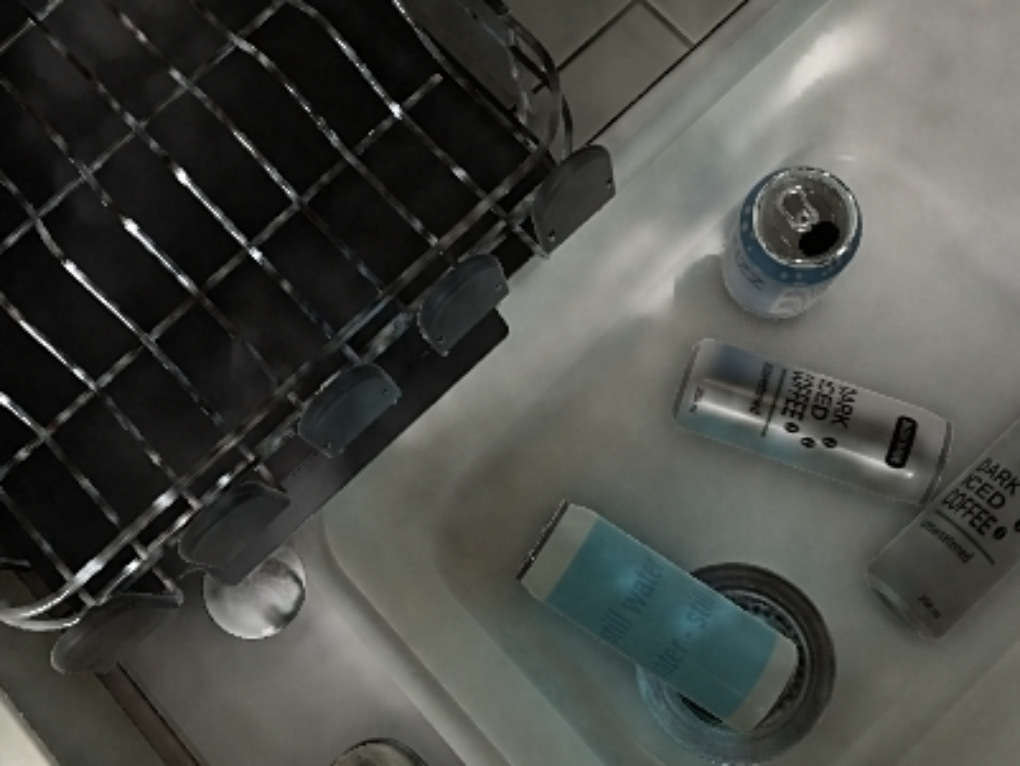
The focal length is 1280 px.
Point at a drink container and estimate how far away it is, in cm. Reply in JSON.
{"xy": [799, 202], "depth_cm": 68.1}
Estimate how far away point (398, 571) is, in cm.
68.7
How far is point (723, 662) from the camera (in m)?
0.707
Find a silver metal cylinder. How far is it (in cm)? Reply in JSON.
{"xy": [741, 410], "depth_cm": 72.9}
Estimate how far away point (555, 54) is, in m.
0.636
